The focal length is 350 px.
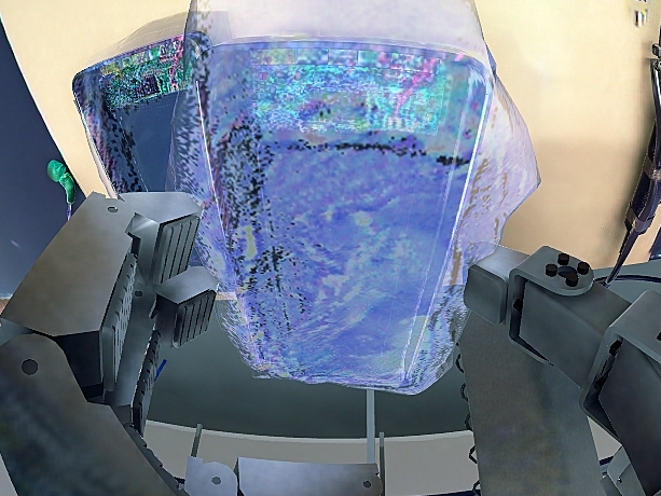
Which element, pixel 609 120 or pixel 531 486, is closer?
pixel 609 120

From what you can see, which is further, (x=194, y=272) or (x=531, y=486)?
(x=531, y=486)

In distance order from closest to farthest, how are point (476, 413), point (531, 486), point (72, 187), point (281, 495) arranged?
point (281, 495)
point (72, 187)
point (531, 486)
point (476, 413)

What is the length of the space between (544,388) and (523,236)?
0.307 m

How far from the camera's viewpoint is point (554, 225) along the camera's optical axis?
0.185 m

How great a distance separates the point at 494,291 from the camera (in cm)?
10.1

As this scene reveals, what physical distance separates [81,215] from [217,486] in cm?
8.5

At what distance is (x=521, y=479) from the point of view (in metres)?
0.323

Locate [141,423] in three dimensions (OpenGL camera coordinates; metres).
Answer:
(-0.052, -0.046, -0.076)

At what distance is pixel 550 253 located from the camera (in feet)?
0.302

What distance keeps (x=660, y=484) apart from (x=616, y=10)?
185 mm

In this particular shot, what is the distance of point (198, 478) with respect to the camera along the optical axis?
3.33 inches

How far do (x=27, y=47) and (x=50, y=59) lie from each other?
22 mm

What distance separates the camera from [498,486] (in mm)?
346

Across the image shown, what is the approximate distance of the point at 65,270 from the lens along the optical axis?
2.20 inches

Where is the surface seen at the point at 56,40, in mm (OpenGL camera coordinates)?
(-151, 110, -123)

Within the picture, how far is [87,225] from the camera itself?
69mm
